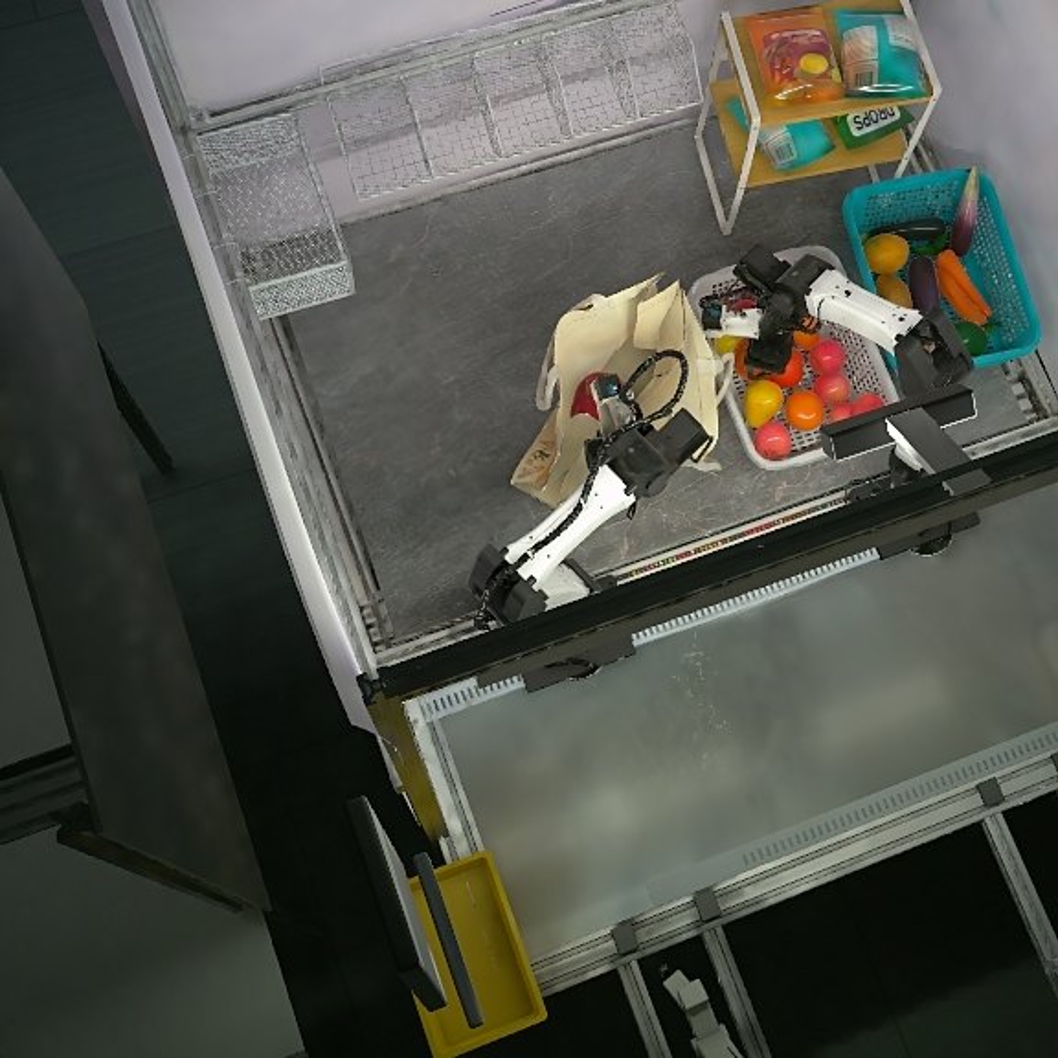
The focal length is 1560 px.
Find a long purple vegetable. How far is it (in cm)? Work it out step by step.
Position in the image: (961, 241)
Edges: (957, 256), (976, 163)
Span in the image = √((976 - 957)² + (256 - 163)²) = 95 px
Actual span ≈ 16.0 cm
Depth = focal length · actual span / span in the image = 1560 · 16.0 / 95 = 262.7 cm
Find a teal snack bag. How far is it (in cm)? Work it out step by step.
Position in the image: (891, 52)
Edges: (841, 57), (917, 48)
Span in the image = √((917 - 841)² + (57 - 48)²) = 77 px
Actual span ≈ 12.0 cm
Depth = focal length · actual span / span in the image = 1560 · 12.0 / 77 = 243.1 cm
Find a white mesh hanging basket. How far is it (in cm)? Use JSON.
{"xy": [274, 281], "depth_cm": 215.9}
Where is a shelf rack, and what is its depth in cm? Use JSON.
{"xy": [748, 168], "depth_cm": 247.6}
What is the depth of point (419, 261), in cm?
261.1
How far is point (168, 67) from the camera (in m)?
2.079
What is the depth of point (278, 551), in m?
3.210
